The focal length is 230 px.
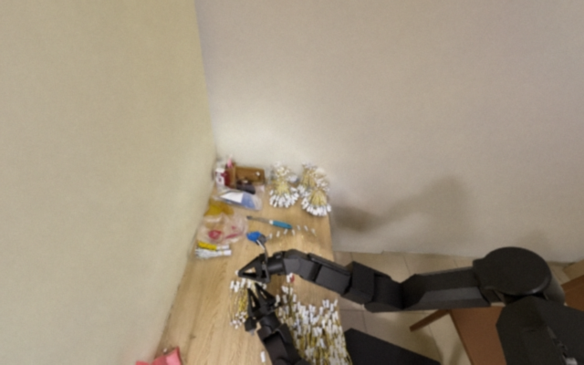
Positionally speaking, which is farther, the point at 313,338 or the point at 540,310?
the point at 313,338

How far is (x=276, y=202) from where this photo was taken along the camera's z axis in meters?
1.20

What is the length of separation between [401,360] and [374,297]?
83.0 centimetres

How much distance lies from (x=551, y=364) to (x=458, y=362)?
1567 mm

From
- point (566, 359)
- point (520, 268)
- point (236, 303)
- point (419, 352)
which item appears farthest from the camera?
point (419, 352)

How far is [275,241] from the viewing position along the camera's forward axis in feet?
3.47

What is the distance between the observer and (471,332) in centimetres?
117.6

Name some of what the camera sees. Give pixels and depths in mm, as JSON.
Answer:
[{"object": "wire bundles", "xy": [281, 190], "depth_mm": 1226}, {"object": "brown holder", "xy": [255, 176], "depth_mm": 1285}]

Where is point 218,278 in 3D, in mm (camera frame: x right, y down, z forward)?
(-286, 374, 911)

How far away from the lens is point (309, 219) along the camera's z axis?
1.17 meters

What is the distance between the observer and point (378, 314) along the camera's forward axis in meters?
1.62

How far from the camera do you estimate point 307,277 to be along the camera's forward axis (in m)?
0.74

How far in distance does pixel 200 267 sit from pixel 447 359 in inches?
64.97

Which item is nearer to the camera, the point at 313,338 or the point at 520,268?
the point at 520,268

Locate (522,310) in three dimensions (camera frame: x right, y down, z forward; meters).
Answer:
(0.467, 0.260, 0.475)

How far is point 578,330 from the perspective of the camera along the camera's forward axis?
427 millimetres

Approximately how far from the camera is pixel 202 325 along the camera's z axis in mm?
796

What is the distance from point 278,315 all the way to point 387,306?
1.221ft
